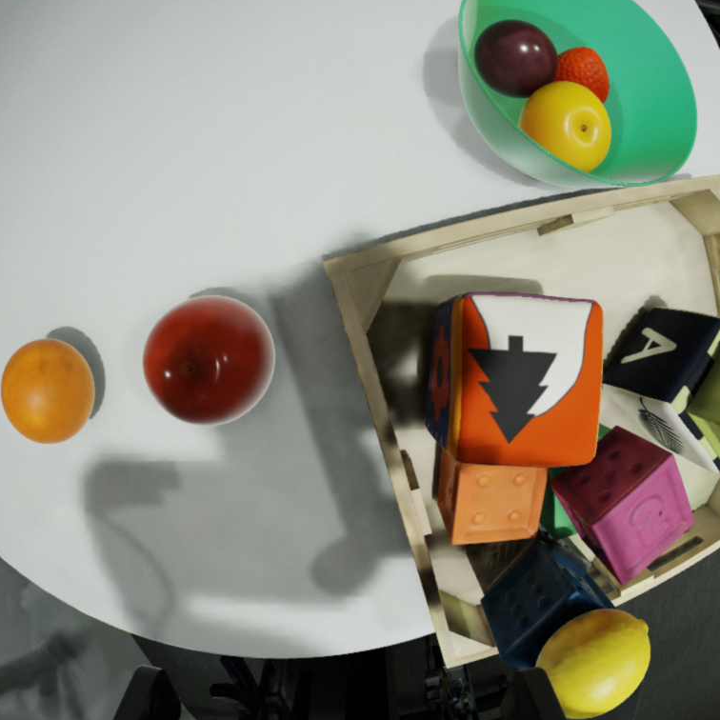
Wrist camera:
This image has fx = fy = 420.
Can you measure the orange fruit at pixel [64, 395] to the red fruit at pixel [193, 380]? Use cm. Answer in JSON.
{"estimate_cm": 10.0}
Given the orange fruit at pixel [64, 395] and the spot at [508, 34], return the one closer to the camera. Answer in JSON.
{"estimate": "spot at [508, 34]"}
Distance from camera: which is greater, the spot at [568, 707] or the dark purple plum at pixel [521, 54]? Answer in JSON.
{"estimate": "dark purple plum at pixel [521, 54]"}
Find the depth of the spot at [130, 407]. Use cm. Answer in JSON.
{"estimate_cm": 27.0}
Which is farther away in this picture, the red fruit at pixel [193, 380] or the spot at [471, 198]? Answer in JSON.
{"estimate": "spot at [471, 198]"}
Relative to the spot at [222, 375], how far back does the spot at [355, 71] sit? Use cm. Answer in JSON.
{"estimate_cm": 4.3}
